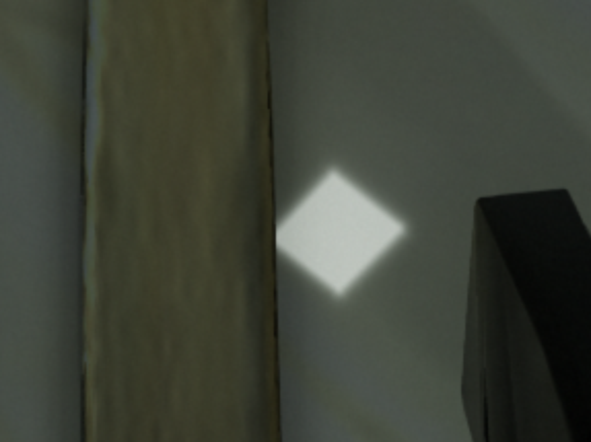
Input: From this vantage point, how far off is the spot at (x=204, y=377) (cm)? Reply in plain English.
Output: Relative to the camera, the spot at (x=204, y=377) sits at a depth of 19.5 centimeters.
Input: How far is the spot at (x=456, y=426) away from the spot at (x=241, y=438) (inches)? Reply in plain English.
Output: The direct distance between the spot at (x=456, y=426) and the spot at (x=241, y=438) works out to 1.2 inches.
